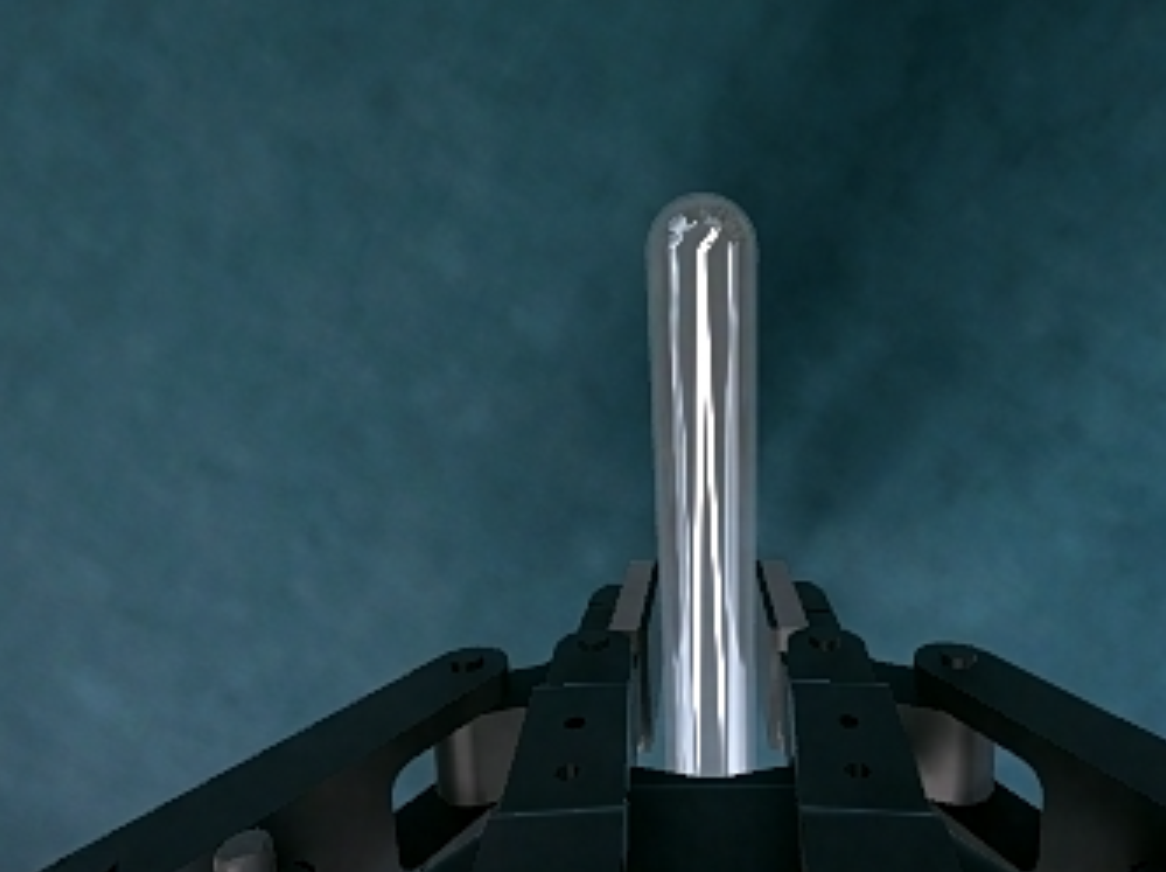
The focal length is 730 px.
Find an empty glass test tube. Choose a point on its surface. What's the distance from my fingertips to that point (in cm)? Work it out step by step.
Where the fingertips would meet: at (708, 620), depth ≈ 15.2 cm
Empty glass test tube: at (688, 443), depth ≈ 13.0 cm
Forward = object depth − fingertip depth = 13.0 − 15.2 = -2.2 cm
Right of the fingertips ≈ -0.4 cm
Down from the fingertips ≈ -3.7 cm
Total distance = √(forward² + right² + down²) = √((-2.2)² + (-0.4)² + (-3.7)²) = 4.3 cm
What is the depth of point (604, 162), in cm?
15.7
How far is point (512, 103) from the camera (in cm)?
15.4
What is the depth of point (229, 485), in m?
0.182
